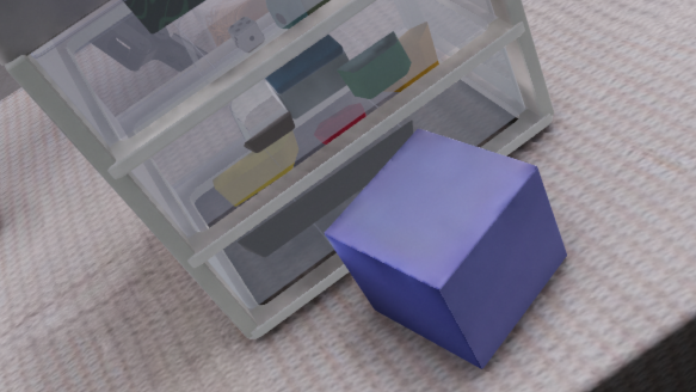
the purple block seen at 444,220 measured width: 9 cm
